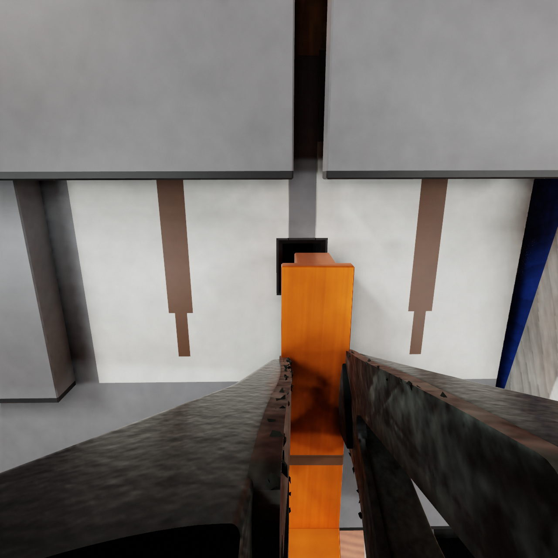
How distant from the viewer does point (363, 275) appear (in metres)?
0.09

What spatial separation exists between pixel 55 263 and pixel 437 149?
0.09 meters

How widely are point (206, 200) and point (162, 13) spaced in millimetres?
34

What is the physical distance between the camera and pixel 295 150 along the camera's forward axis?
7.8 centimetres

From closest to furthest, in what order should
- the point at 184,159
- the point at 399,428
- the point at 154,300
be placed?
the point at 399,428 → the point at 184,159 → the point at 154,300

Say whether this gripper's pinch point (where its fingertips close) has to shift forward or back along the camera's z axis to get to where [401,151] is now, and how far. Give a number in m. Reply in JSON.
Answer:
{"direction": "back", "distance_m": 0.016}

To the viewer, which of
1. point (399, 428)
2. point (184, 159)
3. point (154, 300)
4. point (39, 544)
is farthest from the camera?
point (154, 300)

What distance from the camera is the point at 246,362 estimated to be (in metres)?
0.09

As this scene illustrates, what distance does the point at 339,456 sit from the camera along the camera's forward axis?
0.258 feet

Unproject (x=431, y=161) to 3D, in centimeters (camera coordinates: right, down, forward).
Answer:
(2.8, -2.1, 6.3)

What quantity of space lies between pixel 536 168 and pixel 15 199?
0.333 feet

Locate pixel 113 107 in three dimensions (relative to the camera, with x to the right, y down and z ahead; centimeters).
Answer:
(-2.8, -2.9, 6.0)

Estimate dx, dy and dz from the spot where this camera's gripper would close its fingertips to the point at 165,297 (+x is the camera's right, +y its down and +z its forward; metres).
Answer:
(-0.035, -0.020, 0.007)

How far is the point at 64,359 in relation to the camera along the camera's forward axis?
0.09 m

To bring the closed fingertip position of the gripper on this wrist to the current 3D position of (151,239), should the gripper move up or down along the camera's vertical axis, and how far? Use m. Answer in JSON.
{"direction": "up", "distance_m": 0.033}

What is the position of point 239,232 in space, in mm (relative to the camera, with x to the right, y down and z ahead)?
(-9, -11, 82)

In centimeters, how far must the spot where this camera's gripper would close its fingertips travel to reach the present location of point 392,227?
4.1

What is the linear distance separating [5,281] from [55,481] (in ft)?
0.25

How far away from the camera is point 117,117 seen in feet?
0.20

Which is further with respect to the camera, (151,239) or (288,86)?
(151,239)

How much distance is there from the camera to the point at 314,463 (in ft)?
0.26

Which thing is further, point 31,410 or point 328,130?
point 31,410

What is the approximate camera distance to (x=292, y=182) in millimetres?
80

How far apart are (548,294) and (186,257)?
0.09 m

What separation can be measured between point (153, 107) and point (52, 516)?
0.06 metres

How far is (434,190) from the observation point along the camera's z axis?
8.0cm
